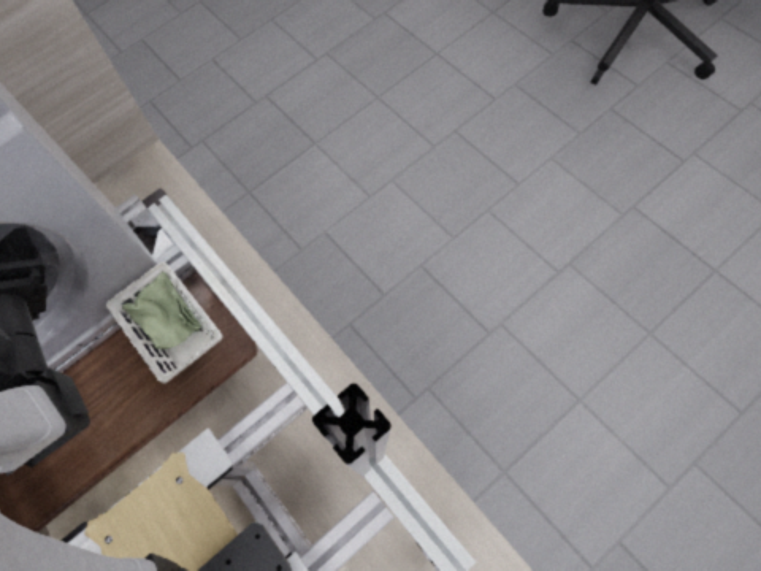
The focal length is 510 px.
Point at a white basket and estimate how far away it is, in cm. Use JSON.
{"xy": [186, 354], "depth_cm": 74.6}
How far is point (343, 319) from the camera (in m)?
1.64
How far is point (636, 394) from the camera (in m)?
1.48
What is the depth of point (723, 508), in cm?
135.4
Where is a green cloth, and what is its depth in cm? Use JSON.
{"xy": [160, 305], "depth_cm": 75.0}
